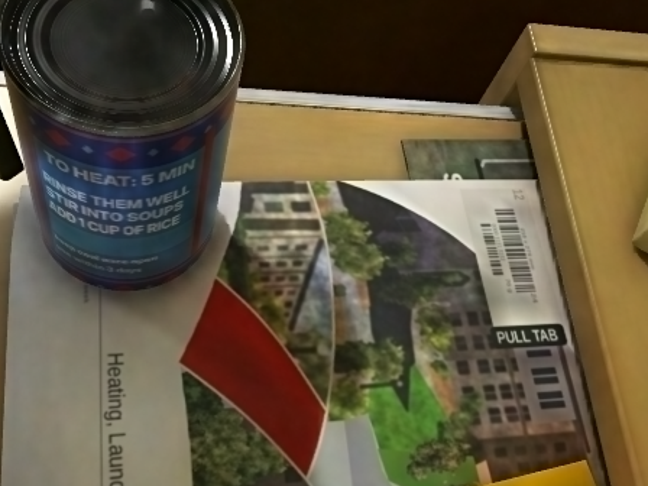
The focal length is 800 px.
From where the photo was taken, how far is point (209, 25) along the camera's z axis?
0.827 ft

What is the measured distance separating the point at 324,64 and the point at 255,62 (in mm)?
49

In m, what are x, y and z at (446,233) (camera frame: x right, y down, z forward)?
(0.055, -0.004, 0.365)

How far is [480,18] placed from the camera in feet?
1.728

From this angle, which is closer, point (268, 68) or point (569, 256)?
point (569, 256)

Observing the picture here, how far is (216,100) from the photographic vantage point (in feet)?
0.772

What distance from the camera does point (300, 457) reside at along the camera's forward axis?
305 millimetres

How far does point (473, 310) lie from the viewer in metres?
0.350

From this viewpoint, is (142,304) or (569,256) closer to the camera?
(142,304)

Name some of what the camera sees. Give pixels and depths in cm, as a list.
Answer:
- blue sealed food tin (136,172): 24.4 cm
- dark grey-green rectangle (457,152): 39.2 cm

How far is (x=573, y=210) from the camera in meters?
0.349

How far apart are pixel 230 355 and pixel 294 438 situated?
0.136ft

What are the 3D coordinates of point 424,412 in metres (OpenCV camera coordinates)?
(0.040, 0.068, 0.323)

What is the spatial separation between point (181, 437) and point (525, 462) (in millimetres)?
137

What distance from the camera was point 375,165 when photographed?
1.252 ft

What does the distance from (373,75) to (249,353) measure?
31.1cm

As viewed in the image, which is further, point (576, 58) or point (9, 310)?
point (576, 58)

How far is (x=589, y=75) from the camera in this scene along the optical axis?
0.390 meters
